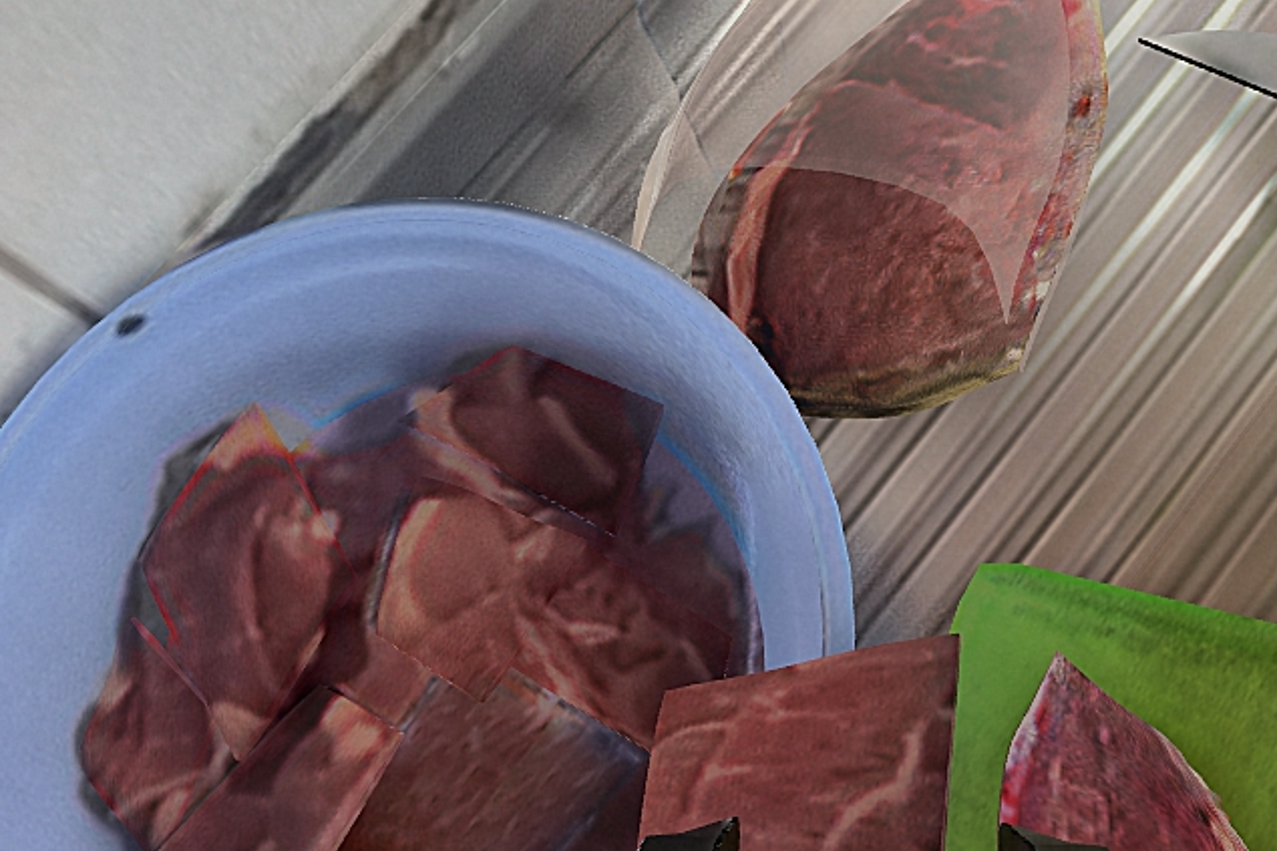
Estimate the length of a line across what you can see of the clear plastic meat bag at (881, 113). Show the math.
Physical size: about 11.9 cm
Edges: (696, 78), (1061, 148)
Apparent size = sqrt((1061 - 696)^2 + (148 - 78)^2) = 372 px
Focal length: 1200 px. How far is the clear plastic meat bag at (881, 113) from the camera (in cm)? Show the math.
Depth = focal length * physical size / apparent size = 1200 * 11.9 / 372 = 38.4 cm
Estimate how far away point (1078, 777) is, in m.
0.342
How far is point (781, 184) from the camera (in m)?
0.390
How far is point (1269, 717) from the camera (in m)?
0.354
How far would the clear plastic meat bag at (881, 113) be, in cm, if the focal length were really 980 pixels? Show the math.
Depth = focal length * physical size / apparent size = 980 * 11.9 / 372 = 31.3 cm
